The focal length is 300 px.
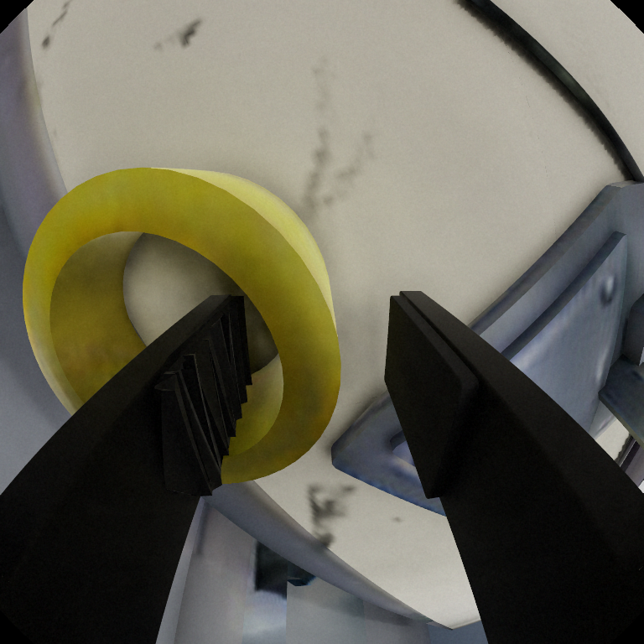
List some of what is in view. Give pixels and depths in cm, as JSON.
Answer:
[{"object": "yellow tape roll", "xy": [266, 245], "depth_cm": 5.5}]

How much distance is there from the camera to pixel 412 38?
0.066 metres

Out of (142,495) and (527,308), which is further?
(527,308)

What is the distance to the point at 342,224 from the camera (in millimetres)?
97

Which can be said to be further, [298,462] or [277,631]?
[277,631]

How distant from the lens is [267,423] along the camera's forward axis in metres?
0.082

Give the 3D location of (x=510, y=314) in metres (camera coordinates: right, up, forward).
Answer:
(0.075, 0.003, 0.102)

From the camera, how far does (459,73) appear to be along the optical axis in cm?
7.2

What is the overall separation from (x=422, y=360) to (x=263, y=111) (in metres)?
0.089

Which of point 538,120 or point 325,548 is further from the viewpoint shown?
point 325,548

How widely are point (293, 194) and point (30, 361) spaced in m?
1.178

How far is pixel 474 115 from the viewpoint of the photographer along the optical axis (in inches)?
3.10

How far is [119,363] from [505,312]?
0.501ft

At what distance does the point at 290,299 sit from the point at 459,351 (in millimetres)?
34

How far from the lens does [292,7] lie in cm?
6.0

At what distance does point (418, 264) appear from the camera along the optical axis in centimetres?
10.4

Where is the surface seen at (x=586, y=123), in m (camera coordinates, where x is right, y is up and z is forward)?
(0.118, 0.089, 0.073)

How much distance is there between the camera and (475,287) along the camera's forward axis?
108 mm
